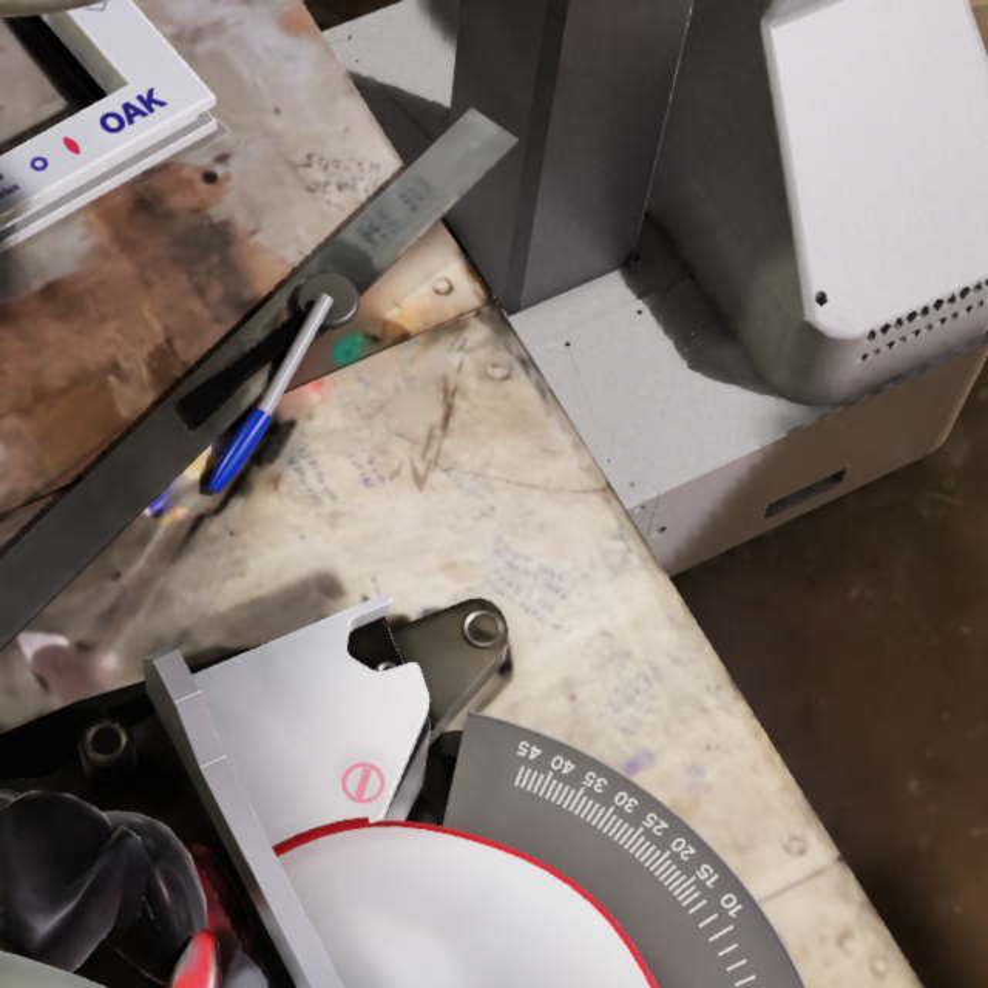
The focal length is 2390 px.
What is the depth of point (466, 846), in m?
1.05
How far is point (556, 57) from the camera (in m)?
1.59
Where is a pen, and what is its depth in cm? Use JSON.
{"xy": [303, 335], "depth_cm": 123.5}
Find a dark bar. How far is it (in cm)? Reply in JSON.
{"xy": [199, 399], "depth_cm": 122.1}
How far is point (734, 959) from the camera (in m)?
1.08
